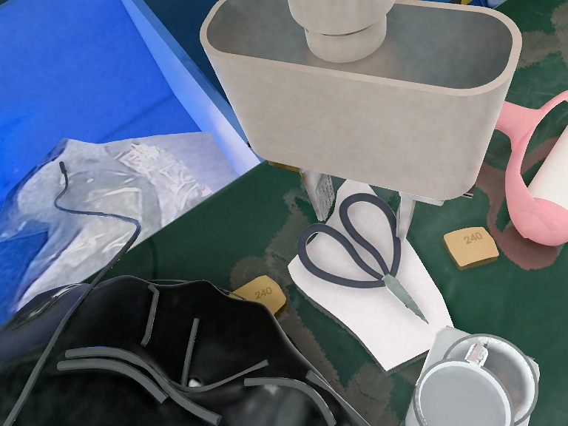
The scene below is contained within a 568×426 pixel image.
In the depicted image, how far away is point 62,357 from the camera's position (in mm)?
312

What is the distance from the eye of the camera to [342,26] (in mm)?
191

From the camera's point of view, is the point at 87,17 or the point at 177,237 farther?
the point at 87,17

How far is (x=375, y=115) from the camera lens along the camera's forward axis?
0.226 meters

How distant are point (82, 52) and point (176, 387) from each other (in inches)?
31.33

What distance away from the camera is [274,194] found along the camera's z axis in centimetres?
44.3

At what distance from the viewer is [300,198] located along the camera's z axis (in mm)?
435

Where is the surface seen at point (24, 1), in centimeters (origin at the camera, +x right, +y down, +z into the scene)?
(-43.1, -35.0, 78.6)

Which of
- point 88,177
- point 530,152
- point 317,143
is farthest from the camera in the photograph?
point 88,177

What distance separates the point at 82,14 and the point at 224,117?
18.23 inches

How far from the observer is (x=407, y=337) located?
35.3cm

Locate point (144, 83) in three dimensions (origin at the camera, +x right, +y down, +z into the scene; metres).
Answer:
(-0.303, -0.280, 1.028)

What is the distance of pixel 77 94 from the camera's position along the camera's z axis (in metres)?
0.957

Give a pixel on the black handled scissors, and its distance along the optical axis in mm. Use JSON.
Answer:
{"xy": [401, 293], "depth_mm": 350}

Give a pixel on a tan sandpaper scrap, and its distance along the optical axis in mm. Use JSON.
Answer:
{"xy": [473, 250], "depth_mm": 375}

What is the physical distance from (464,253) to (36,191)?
65.4 centimetres

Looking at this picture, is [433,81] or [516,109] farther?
[516,109]

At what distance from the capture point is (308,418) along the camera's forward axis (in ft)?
0.918

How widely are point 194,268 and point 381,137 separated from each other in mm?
240
